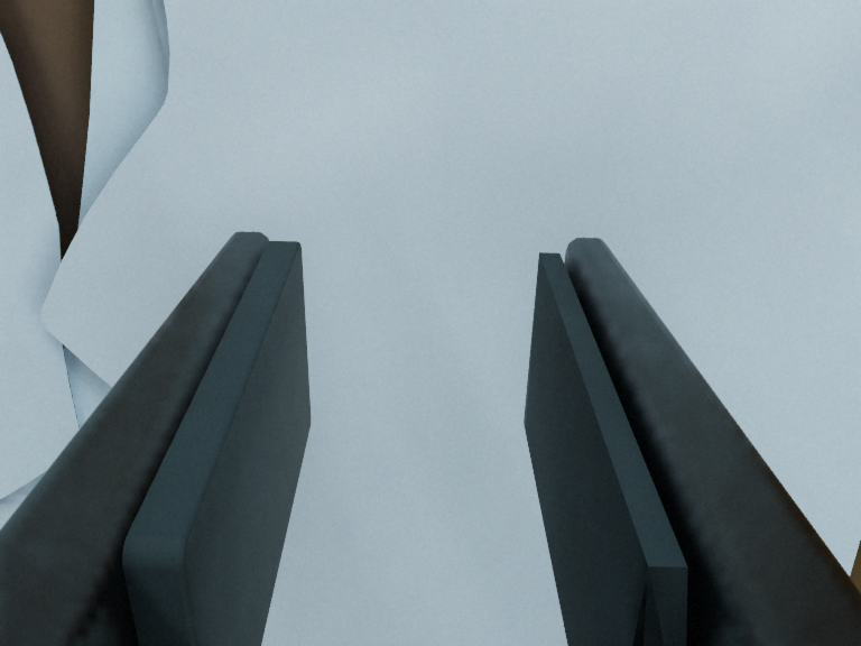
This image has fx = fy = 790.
(1) To get the spot at (x=440, y=627) straight ahead of the gripper, up or down in its camera view?
Solution: down
(2) Can you see if the spot at (x=351, y=98) is left of the fingertips? True or false?
Solution: true
(3) how much to move the arm left or right and up or down so it lines up with the spot at (x=466, y=101)
Report lengths in mm. Digits only. Positive means right and up.
Solution: +9, +7
(4) Robot, how far forward along the approach axis is the spot at (x=351, y=98) from your fingertips? Report lengths in mm. Digits only.
Solution: 81
(5) Tell me the sideways offset of the spot at (x=440, y=627) relative to the end effector. Report lengths in mm. Digits only. Use signs: + is right.
Solution: +4
(6) Would a 30 millimeters advance of the TCP along its approach vector fall short of the spot at (x=440, y=627)? True or false?
Solution: true
(7) How much further along its pointing direction must the tool tip go to reach the level of the spot at (x=466, y=101)? Report lengths in mm. Digits only.
Solution: 83
